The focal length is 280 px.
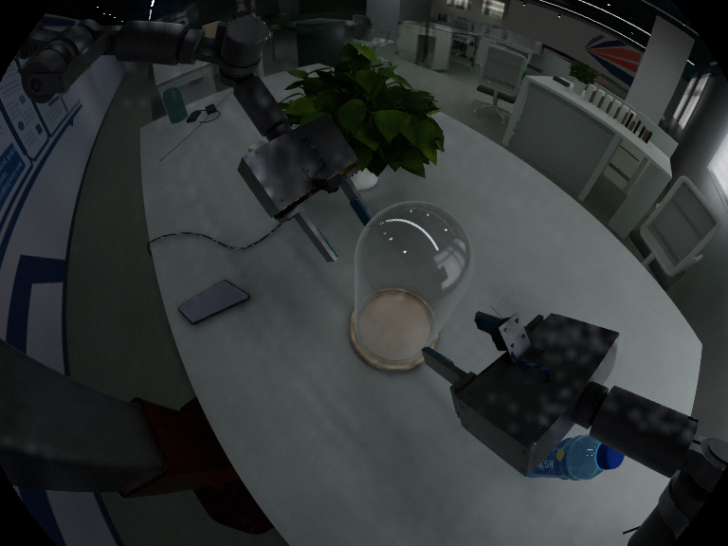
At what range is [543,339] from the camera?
22.2 cm

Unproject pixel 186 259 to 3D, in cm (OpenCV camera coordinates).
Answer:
(-43.6, -3.4, 60.0)

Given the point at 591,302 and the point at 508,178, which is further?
the point at 508,178

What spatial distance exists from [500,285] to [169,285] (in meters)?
0.764

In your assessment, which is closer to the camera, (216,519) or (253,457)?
(253,457)

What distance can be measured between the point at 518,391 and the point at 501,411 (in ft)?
0.078

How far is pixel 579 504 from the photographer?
11.86 inches

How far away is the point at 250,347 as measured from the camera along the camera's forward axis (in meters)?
0.491

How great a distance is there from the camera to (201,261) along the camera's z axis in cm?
59.8

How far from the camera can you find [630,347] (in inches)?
19.08

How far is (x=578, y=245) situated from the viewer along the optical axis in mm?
668

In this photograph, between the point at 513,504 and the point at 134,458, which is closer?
the point at 134,458

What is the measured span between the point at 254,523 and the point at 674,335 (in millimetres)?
1450

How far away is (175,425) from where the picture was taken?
0.376 meters

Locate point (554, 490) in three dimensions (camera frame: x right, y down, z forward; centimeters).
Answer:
(35.4, 40.5, 33.1)

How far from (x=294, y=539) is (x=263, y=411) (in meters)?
0.235

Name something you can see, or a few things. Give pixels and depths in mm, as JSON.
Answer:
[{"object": "phone", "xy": [211, 303], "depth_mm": 528}, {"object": "clear glass dome cover", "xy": [416, 297], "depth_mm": 282}, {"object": "green potted plant", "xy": [381, 134], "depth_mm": 465}]

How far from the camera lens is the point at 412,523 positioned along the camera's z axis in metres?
0.324
